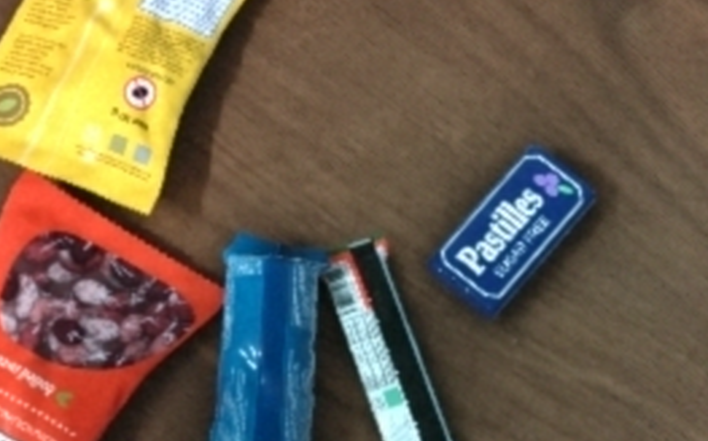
Operator: If I'm looking through this camera, how far away is the red candy bag at pixel (44, 337) (centimeters)? Leave out the unit.
Robot: 88.2
Operator: The yellow snack packet at pixel (60, 84) is how far from the camera (centimeters)? Leave out the unit.
Robot: 92.2
Operator: How far away from the viewer does the small blue candy pack at pixel (496, 224) sit (centimeters)? Leave out the unit.
Robot: 89.4
Operator: dist the small blue candy pack at pixel (496, 224) to the red candy bag at pixel (44, 337) (centimeters)? Leave out the unit.
Robot: 21.7
Operator: Tell me how far into the scene the spot at (1, 162) sits, measured from the camera. (Unit: centimeters) Leave out the unit.
Robot: 94.0
